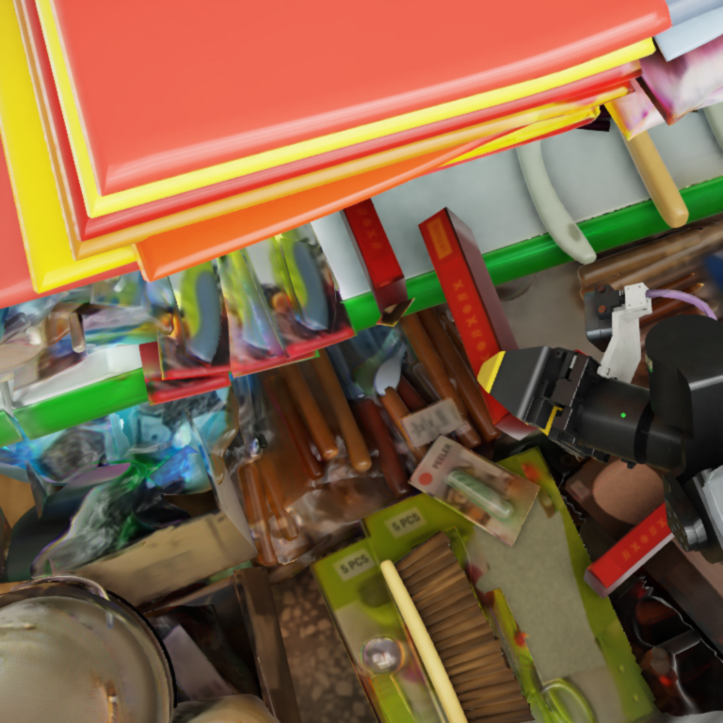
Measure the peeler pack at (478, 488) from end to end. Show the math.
Real size ≈ 13.3 cm
Edge pixels: (423, 455), (526, 517)
Size in pixels = √((526 - 423)² + (517 - 455)²) = 120 px
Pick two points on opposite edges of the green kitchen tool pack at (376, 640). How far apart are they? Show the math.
Real size ≈ 6.4 cm
Edge pixels: (347, 653), (402, 630)
Size in pixels = √((402 - 347)² + (653 - 630)²) = 60 px
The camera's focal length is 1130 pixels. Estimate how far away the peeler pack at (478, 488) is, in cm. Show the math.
Depth = focal length · real size / size in pixels = 1130 · 13.3 / 120 = 125.2 cm
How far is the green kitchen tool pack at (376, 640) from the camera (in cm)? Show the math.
Depth = focal length · real size / size in pixels = 1130 · 6.4 / 60 = 120.5 cm
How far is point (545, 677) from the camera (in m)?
1.171
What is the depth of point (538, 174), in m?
1.047
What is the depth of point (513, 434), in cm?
93.1
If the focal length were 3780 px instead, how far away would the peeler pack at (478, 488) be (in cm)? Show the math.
Depth = focal length · real size / size in pixels = 3780 · 13.3 / 120 = 418.9 cm
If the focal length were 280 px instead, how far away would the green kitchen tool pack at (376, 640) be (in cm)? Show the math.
Depth = focal length · real size / size in pixels = 280 · 6.4 / 60 = 29.9 cm
